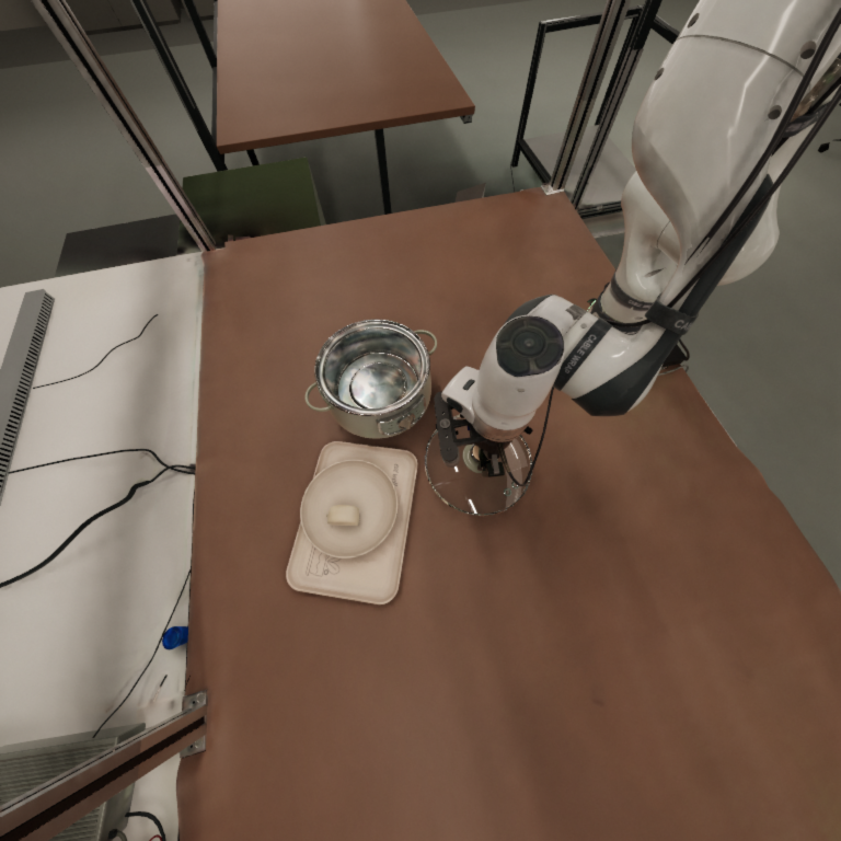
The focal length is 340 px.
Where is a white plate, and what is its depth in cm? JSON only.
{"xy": [359, 479], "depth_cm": 73.8}
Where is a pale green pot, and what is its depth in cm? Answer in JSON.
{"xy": [375, 359], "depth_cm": 82.5}
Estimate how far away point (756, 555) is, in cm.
66.6
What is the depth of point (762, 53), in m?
0.235
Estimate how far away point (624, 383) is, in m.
0.374
